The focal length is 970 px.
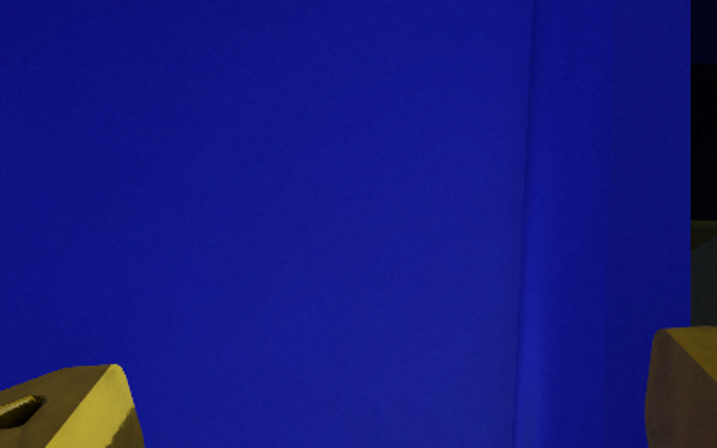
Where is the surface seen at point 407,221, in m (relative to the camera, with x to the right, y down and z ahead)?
(0.019, -0.001, 0.382)

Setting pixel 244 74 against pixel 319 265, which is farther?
pixel 244 74

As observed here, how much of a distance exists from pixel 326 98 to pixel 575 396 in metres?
0.226

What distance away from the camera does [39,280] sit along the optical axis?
1.246 ft

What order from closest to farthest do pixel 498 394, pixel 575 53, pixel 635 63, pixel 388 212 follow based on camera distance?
1. pixel 635 63
2. pixel 575 53
3. pixel 498 394
4. pixel 388 212

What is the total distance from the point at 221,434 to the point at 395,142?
133 mm

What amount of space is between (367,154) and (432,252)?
1.90 inches

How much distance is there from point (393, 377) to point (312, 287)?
46 mm

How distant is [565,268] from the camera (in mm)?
236

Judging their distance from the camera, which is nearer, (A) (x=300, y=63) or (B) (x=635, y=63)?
(B) (x=635, y=63)

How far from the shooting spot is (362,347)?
367 millimetres

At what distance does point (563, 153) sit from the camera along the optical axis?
260 mm

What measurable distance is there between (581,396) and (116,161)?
0.836ft

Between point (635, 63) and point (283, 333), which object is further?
point (283, 333)

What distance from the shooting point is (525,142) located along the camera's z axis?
1.282 feet

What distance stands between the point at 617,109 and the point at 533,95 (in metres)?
0.195

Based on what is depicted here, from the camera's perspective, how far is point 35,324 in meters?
0.374

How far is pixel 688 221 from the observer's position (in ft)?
0.563

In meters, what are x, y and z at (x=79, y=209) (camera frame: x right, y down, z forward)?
(-0.112, -0.006, 0.389)

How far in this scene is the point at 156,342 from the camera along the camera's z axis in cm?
37.0

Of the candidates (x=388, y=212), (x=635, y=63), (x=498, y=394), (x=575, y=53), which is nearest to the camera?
(x=635, y=63)

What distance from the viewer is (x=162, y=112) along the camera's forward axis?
0.401 meters

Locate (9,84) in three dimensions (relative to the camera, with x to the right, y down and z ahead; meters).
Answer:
(-0.148, -0.059, 0.407)
